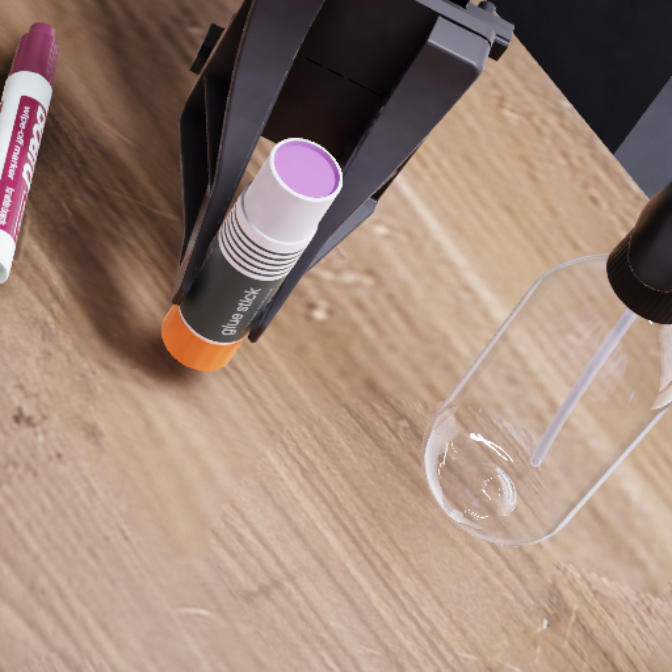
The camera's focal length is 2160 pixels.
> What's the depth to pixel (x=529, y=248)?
86.4 cm.
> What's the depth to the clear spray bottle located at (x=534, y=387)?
69.7 cm.
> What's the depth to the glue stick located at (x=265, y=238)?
68.1 cm.
